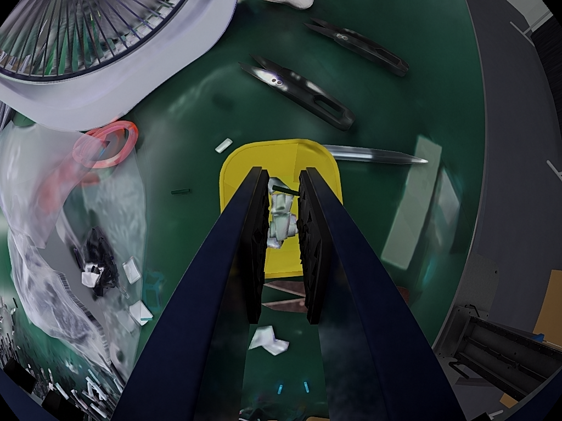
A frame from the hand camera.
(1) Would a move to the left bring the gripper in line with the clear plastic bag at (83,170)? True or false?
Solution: true
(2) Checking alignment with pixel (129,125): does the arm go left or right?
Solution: left
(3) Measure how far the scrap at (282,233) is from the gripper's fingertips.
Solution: 5.0 centimeters
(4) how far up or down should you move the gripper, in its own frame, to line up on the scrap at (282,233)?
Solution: 3.6 centimeters down
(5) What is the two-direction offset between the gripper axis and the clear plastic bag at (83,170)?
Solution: 12.3 centimeters left; 1.3 centimeters up
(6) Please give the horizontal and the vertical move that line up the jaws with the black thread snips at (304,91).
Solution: 1.6 centimeters right; 4.9 centimeters up
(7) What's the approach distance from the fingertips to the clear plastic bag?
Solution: 2.0 centimeters
